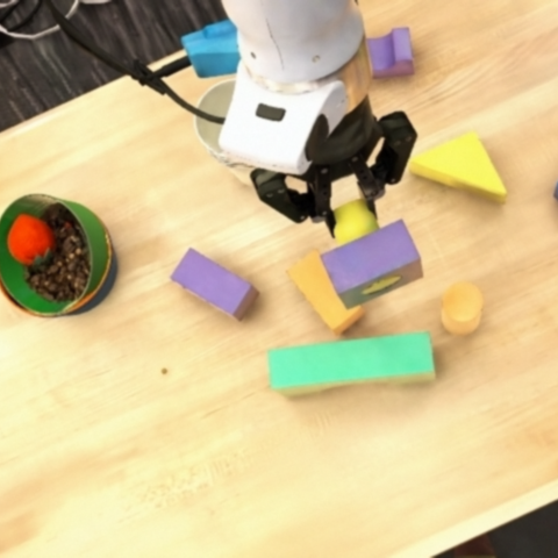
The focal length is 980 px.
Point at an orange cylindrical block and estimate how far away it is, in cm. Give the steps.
Position in the image: (470, 300)
Endpoints: (442, 308), (482, 308)
Size in pixels = 482 − 442 = 40 px
Real size ≈ 3.7 cm
Distance = focal length × real size ÷ size in pixels = 980 × 3.7 ÷ 40 = 90.7 cm
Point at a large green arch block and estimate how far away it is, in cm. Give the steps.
Position in the image: (336, 364)
Endpoints: (269, 374), (433, 356)
Size in pixels = √((433 − 269)² + (374 − 356)²) = 165 px
Real size ≈ 15.2 cm
Distance = focal length × real size ÷ size in pixels = 980 × 15.2 ÷ 165 = 90.3 cm
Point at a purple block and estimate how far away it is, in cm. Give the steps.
Position in the image: (364, 264)
Endpoints: (332, 283), (415, 246)
Size in pixels = √((415 − 332)² + (283 − 246)²) = 91 px
Real size ≈ 7.5 cm
Distance = focal length × real size ÷ size in pixels = 980 × 7.5 ÷ 91 = 80.8 cm
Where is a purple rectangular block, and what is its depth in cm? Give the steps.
Position in the image: (190, 277)
Endpoints: (179, 263), (251, 306)
Size in pixels = √((251 − 179)² + (306 − 263)²) = 84 px
Real size ≈ 8.4 cm
Distance = focal length × real size ÷ size in pixels = 980 × 8.4 ÷ 84 = 98.0 cm
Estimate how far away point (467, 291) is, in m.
0.904
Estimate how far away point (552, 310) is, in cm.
97.0
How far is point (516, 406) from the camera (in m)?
0.953
